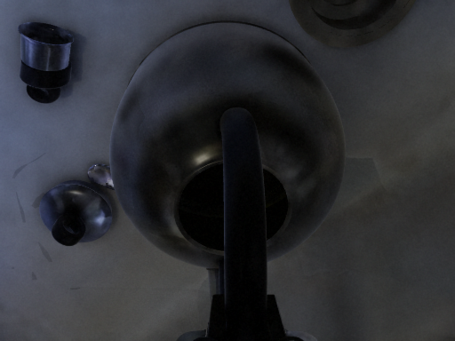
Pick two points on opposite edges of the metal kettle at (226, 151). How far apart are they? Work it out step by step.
Real span ≈ 18.0 cm
Edges: (172, 257), (285, 38)
Apparent span = √((285 − 172)² + (257 − 38)²) = 246 px
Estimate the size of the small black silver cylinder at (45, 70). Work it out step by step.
Real span ≈ 6.7 cm
Edges: (45, 23), (45, 103)
Apparent span = 103 − 23 = 80 px
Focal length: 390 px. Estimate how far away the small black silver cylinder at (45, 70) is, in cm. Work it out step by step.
Distance from the camera = focal length × real span / apparent span = 390 × 6.7 / 80 = 32.7 cm
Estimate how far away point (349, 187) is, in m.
0.416
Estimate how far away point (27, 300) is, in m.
0.492
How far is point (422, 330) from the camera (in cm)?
32.8
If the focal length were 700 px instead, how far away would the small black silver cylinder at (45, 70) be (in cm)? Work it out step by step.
Distance from the camera = focal length × real span / apparent span = 700 × 6.7 / 80 = 58.6 cm
